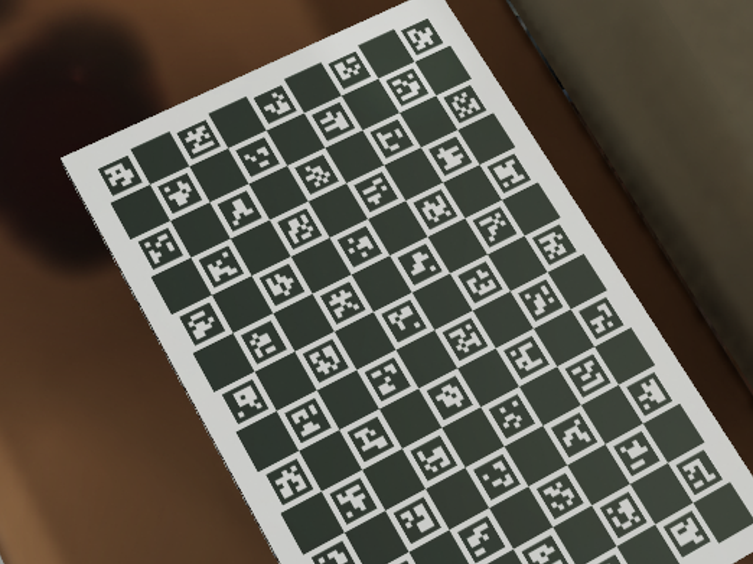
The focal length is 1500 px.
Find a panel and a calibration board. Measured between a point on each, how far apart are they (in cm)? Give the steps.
Panel: at (690, 31), depth: about 74.1 cm
Calibration board: at (250, 218), depth: about 67.5 cm
Gap across the image: about 23.6 cm
Depth gap = 74.1 - 67.5 = 6.6 cm
Total distance = sqrt(gap across the image^2 + depth gap^2) = sqrt(23.6^2 + 6.6^2) = 24.5 cm
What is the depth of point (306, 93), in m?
0.70
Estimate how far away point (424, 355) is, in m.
0.66
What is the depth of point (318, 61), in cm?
70.5
